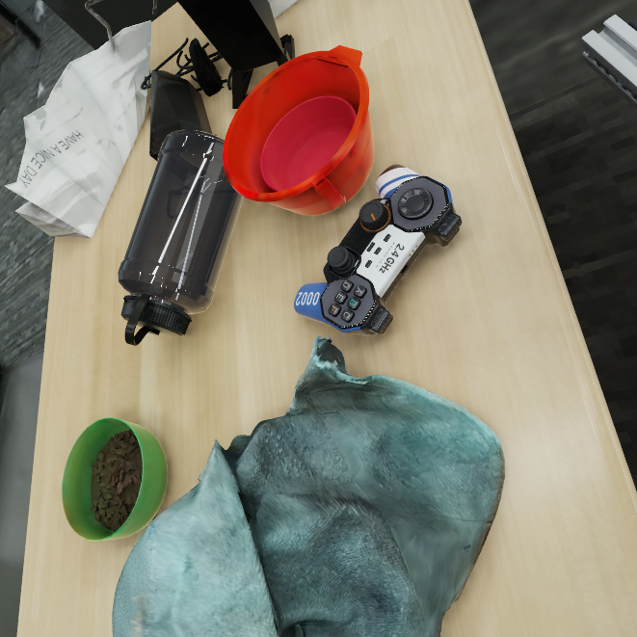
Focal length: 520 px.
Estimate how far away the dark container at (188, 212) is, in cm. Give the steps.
Real size ≈ 17.2 cm
Edges: (159, 302), (214, 134)
Size in pixels = sqrt((214 - 159)^2 + (302 - 134)^2) = 177 px
Depth = focal length * real size / size in pixels = 520 * 17.2 / 177 = 50.5 cm
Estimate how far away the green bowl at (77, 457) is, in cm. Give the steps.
Real size ≈ 12.0 cm
Edges: (114, 417), (114, 539)
Size in pixels = 539 - 417 = 122 px
Depth = focal length * real size / size in pixels = 520 * 12.0 / 122 = 51.1 cm
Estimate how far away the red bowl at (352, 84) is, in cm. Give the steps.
Real size ≈ 14.2 cm
Edges: (289, 60), (304, 214)
Size in pixels = sqrt((304 - 289)^2 + (214 - 60)^2) = 155 px
Depth = focal length * real size / size in pixels = 520 * 14.2 / 155 = 47.6 cm
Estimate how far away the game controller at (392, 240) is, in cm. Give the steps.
Real size ≈ 13.9 cm
Edges: (332, 326), (435, 180)
Size in pixels = sqrt((435 - 332)^2 + (326 - 180)^2) = 179 px
Depth = focal length * real size / size in pixels = 520 * 13.9 / 179 = 40.4 cm
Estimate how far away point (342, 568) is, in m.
0.34
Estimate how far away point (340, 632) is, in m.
0.34
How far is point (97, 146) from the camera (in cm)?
71.3
